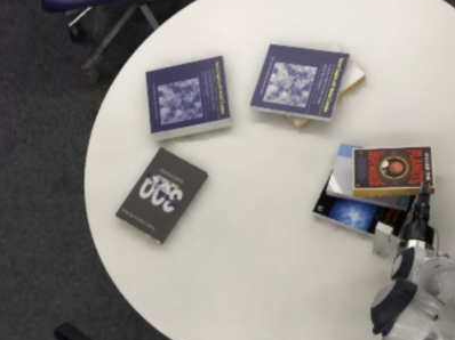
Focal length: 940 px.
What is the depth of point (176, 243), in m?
2.57
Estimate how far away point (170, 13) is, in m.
3.69
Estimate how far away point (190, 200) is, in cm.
259.1
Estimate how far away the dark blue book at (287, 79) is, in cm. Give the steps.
Actual span ~ 22.9 cm
Endpoints: (259, 75), (340, 87)
Span in pixels = sqrt((340 - 259)**2 + (87 - 75)**2) = 82 px
Distance from the camera = focal length * actual span / span in pixels = 940 * 22.9 / 82 = 262.5 cm
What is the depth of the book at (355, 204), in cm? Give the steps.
Actual span ~ 23.2 cm
Endpoints: (320, 194), (406, 219)
Span in pixels = sqrt((406 - 320)**2 + (219 - 194)**2) = 90 px
Distance from the camera = focal length * actual span / span in pixels = 940 * 23.2 / 90 = 242.3 cm
